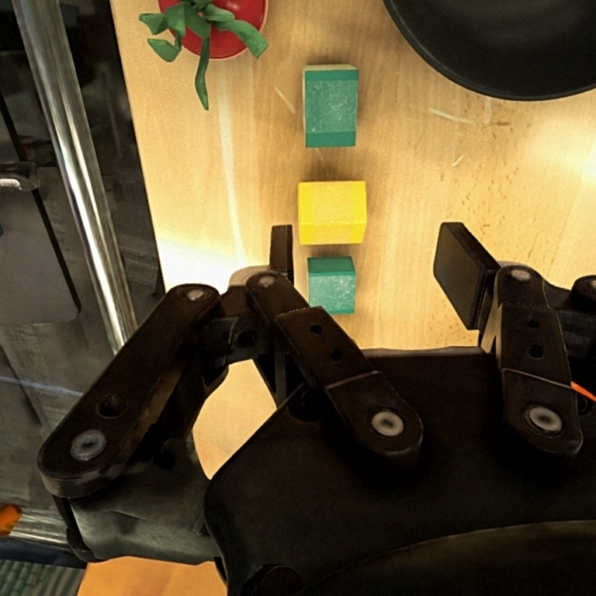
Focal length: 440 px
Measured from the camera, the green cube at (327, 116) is 9.1 inches away.
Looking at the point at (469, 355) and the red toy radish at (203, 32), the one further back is the red toy radish at (203, 32).
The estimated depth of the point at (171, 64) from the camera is 9.9 inches.
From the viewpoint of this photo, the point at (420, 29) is 8.5 inches away.
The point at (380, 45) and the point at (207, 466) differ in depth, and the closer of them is the point at (380, 45).
